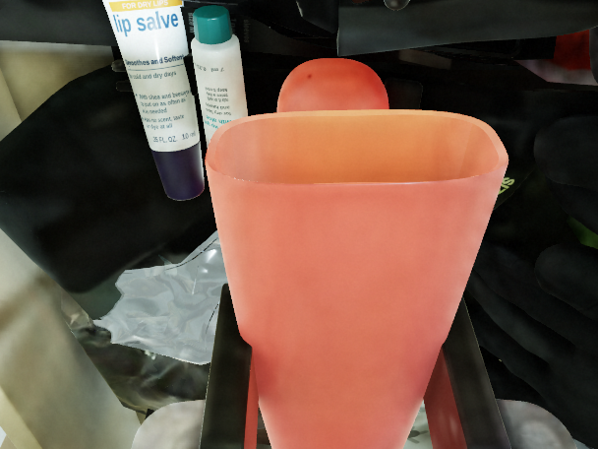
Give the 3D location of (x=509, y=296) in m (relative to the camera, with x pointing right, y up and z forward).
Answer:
(0.086, -0.030, 0.201)

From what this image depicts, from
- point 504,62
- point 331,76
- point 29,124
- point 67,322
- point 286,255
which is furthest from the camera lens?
point 67,322

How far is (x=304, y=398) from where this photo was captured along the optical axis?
101 millimetres

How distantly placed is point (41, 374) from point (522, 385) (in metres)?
0.225

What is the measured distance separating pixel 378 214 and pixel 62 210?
165 millimetres

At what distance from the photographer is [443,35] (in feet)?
0.390

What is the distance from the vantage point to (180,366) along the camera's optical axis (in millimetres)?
259

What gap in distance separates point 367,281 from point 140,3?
131 millimetres

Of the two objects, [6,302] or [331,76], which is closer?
[331,76]

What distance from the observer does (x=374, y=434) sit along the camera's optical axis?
11.1 centimetres

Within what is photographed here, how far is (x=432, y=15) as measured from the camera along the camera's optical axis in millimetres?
115

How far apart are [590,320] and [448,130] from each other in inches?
5.51

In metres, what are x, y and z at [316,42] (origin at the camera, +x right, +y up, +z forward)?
(0.007, 0.070, 0.189)

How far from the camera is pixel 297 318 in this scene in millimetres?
83

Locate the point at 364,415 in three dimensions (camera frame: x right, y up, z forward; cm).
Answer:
(1.4, -4.1, 10.5)

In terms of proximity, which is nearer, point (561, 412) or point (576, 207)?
point (576, 207)

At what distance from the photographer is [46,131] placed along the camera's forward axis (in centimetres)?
17.6

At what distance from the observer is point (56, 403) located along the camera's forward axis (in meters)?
0.241

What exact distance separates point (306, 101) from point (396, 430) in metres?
0.095

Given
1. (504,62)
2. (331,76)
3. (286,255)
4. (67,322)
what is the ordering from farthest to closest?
(67,322) > (504,62) > (331,76) > (286,255)

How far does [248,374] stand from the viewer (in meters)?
0.087

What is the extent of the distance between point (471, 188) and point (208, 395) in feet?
0.181

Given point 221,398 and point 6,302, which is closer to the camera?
point 221,398
